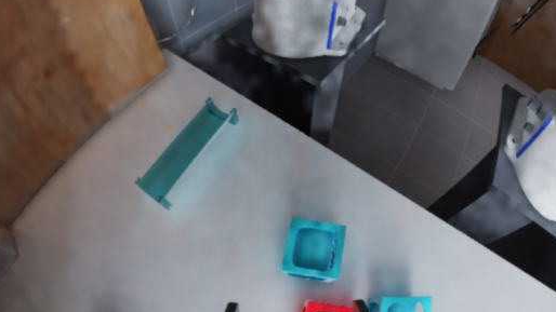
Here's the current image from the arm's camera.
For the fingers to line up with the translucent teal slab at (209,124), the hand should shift 9.8 centimetres left.
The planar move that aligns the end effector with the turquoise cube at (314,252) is 1.7 centimetres right and 2.2 centimetres up.
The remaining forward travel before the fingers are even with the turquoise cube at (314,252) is 5.2 centimetres.
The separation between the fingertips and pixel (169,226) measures 16.3 centimetres.
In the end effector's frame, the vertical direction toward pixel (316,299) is down.
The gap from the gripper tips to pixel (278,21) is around 33.3 centimetres.
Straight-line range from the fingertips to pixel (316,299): 7.7 centimetres.
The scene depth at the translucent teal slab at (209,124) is 31.4 centimetres.
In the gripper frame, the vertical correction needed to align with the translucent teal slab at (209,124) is 13.8 centimetres up.
